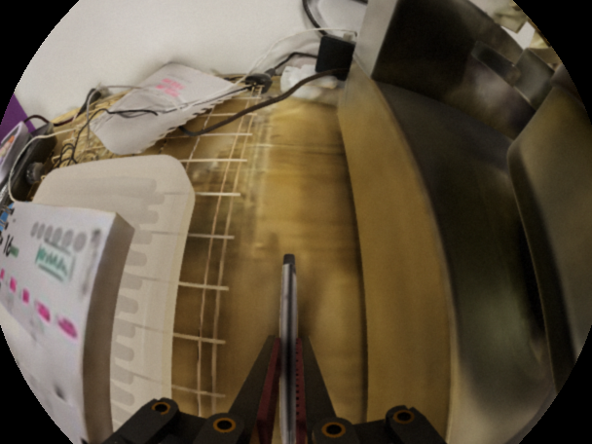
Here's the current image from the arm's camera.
the wire rack at pixel (x=212, y=236) depth: 0.140 m
the dark electrical cord at pixel (x=269, y=72) depth from viewpoint: 0.255 m
estimated depth of the point at (x=134, y=131): 0.172 m
straight-line distance the dark electrical cord at pixel (x=269, y=72) to the wire rack at pixel (x=212, y=236): 0.252 m
the black cord at pixel (x=185, y=130) to the point at (x=373, y=227) straight line: 0.188 m
closest to lens, the point at (x=373, y=227) or the black cord at pixel (x=185, y=130): The point at (x=373, y=227)
the point at (x=316, y=187) depth from viewpoint: 0.193 m
the point at (x=316, y=187)–the point at (x=206, y=147) distance: 0.123 m
